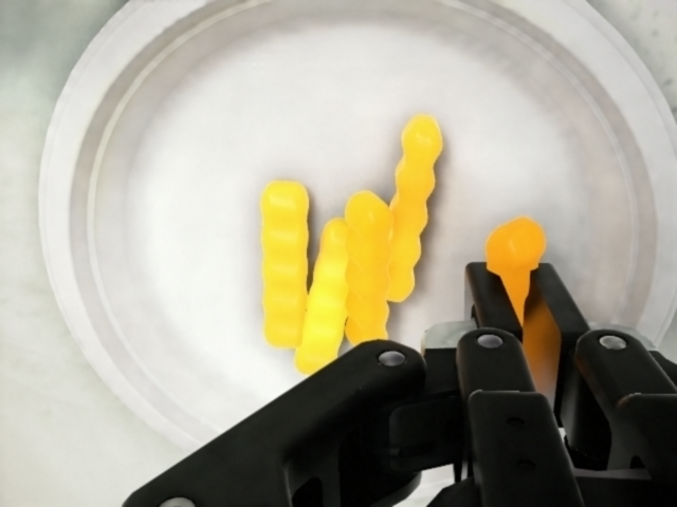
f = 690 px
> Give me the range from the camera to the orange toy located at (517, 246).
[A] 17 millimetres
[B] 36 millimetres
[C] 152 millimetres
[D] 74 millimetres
[C] 152 millimetres
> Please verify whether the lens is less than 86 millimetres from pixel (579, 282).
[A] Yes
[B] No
[B] No
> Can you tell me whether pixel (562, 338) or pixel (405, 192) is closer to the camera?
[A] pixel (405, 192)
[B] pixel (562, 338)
[B] pixel (562, 338)
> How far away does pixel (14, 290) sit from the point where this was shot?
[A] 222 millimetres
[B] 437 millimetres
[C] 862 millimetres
[A] 222 millimetres
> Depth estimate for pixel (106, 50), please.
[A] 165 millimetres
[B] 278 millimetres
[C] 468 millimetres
[A] 165 millimetres
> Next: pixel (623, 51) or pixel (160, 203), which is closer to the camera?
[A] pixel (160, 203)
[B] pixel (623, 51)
[B] pixel (623, 51)
